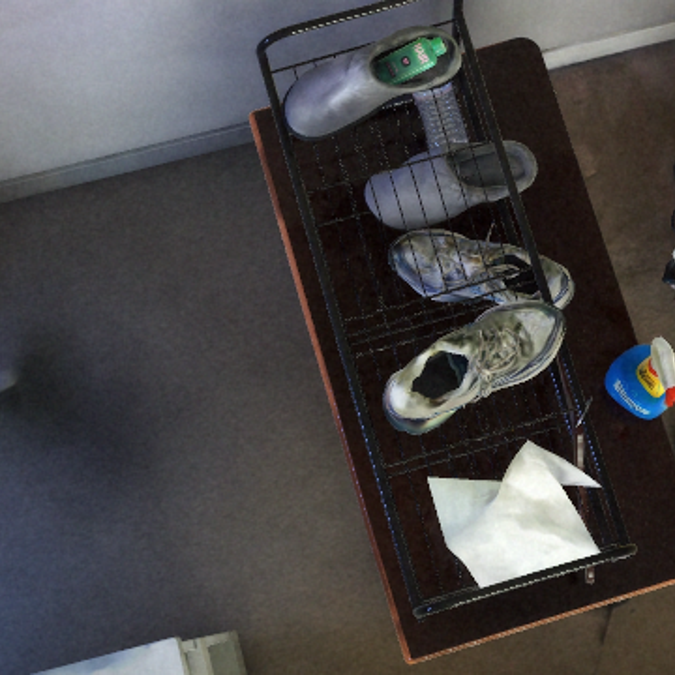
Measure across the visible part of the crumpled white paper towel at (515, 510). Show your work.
True size ≈ 22.2 cm
Edge pixels: (442, 532), (601, 485)
Size in pixels = √((601 - 442)² + (532 - 485)²) = 166 px
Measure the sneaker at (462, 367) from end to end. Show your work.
True size ≈ 27.1 cm
Edge pixels: (384, 408), (564, 315)
Size in pixels = √((564 - 384)² + (408 - 315)²) = 203 px
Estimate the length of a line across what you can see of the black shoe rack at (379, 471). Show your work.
True size ≈ 29.8 cm
Edge pixels: (334, 330), (541, 266)
Size in pixels = √((541 - 334)² + (330 - 266)²) = 217 px
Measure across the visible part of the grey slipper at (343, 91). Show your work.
True size ≈ 26.3 cm
Edge pixels: (283, 119), (455, 42)
Size in pixels = √((455 - 283)² + (119 - 42)²) = 188 px
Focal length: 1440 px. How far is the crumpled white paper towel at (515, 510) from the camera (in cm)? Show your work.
Distance = focal length · true size / size in pixels = 1440 · 22.2 / 166 = 192.6 cm
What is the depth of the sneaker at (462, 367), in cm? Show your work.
Distance = focal length · true size / size in pixels = 1440 · 27.1 / 203 = 192.2 cm
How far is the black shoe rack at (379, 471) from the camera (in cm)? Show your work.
Distance = focal length · true size / size in pixels = 1440 · 29.8 / 217 = 197.8 cm
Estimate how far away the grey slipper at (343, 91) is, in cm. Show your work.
Distance = focal length · true size / size in pixels = 1440 · 26.3 / 188 = 201.4 cm
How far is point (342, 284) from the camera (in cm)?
229.4
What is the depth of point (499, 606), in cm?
220.2
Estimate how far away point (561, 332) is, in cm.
193.8
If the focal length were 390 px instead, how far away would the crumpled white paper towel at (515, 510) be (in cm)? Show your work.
Distance = focal length · true size / size in pixels = 390 · 22.2 / 166 = 52.2 cm
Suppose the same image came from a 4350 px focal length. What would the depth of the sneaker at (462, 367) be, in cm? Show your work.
Distance = focal length · true size / size in pixels = 4350 · 27.1 / 203 = 580.7 cm
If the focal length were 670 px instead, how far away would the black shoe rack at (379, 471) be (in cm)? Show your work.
Distance = focal length · true size / size in pixels = 670 · 29.8 / 217 = 92.0 cm
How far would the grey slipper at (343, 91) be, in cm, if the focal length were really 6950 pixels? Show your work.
Distance = focal length · true size / size in pixels = 6950 · 26.3 / 188 = 972.3 cm
